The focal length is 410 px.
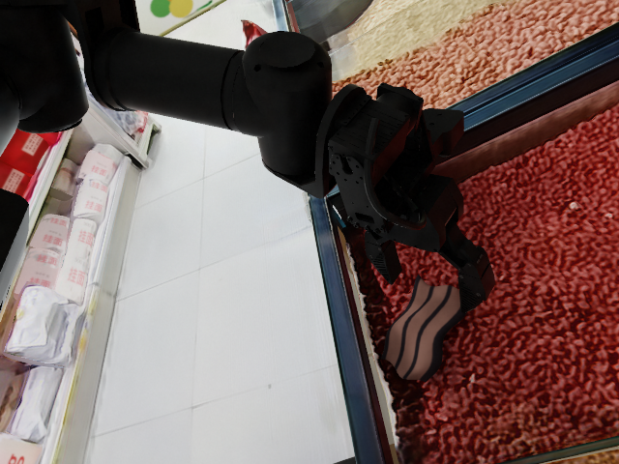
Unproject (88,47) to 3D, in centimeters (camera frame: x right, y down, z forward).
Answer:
(-20.2, -16.9, 37.5)

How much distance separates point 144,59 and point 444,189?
30.3 cm

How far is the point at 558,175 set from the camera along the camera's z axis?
1.884 ft

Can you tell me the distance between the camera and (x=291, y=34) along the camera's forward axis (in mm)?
350

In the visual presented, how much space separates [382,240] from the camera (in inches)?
18.70

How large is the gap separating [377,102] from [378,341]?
328 millimetres

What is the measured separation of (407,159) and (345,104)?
0.374 feet

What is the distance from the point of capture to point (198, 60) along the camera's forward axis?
0.37 metres

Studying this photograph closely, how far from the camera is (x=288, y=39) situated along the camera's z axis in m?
0.35

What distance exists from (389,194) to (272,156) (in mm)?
121

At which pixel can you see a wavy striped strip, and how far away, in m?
(429, 318), 0.516 m

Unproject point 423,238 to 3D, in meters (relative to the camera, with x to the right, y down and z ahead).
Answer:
(0.111, 0.006, 0.401)

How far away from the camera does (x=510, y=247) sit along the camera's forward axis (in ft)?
1.83

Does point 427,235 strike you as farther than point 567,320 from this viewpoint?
No

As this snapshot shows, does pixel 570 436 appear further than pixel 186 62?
Yes

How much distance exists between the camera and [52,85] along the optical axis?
38.6cm

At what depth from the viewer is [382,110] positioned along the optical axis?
34.3 cm

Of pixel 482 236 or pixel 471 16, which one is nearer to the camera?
pixel 482 236
